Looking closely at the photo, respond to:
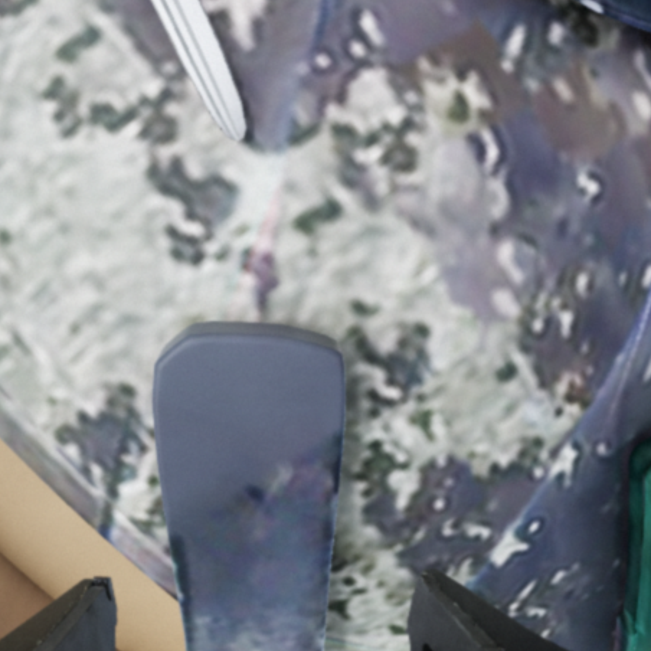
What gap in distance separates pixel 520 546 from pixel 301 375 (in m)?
0.080

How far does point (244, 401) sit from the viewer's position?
9.6cm

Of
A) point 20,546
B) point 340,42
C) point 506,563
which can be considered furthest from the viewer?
point 20,546

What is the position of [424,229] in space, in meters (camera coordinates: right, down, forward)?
(0.019, -0.018, 0.102)

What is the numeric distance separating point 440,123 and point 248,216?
0.130ft

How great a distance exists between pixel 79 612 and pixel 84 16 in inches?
4.01

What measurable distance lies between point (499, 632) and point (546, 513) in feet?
0.233

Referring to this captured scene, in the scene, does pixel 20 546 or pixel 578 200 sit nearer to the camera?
pixel 578 200

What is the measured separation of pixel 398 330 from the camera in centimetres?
10.7

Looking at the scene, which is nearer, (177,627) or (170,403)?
(170,403)

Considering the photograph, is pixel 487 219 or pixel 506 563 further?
pixel 506 563

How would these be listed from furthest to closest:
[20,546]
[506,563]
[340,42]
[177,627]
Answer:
[177,627] > [20,546] > [506,563] > [340,42]

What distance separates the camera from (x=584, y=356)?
0.374 ft

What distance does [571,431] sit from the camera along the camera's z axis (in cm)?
11.9

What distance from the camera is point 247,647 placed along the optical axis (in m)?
0.116

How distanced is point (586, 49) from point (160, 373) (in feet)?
0.346

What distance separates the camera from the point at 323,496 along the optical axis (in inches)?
4.10

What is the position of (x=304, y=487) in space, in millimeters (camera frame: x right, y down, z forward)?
(-4, 31, 103)

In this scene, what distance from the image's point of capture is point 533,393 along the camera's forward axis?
115 mm

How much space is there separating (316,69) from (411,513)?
0.095 metres

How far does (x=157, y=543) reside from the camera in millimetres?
116

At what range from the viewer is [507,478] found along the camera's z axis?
0.397ft

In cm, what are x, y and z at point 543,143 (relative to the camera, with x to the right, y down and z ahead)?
(4.4, -3.6, 9.9)
